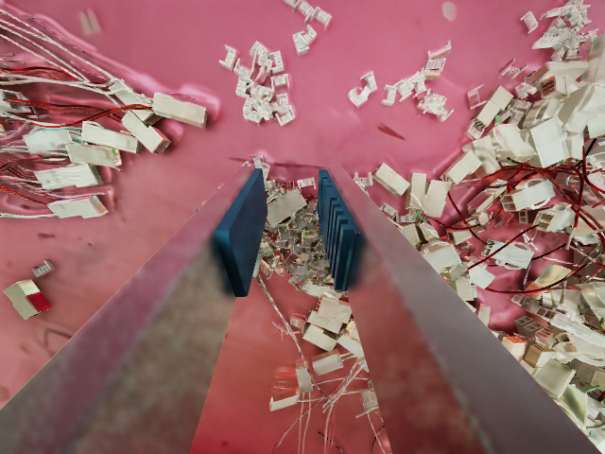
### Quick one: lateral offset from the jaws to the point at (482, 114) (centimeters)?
right 13

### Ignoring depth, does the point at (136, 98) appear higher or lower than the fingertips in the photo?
higher

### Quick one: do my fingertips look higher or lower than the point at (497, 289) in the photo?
higher

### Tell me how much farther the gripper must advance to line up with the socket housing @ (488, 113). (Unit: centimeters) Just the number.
6

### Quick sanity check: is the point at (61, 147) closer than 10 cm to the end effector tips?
no

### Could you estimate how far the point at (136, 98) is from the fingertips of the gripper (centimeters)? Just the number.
11

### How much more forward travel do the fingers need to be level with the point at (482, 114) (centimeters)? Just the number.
6

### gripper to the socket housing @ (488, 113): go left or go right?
right

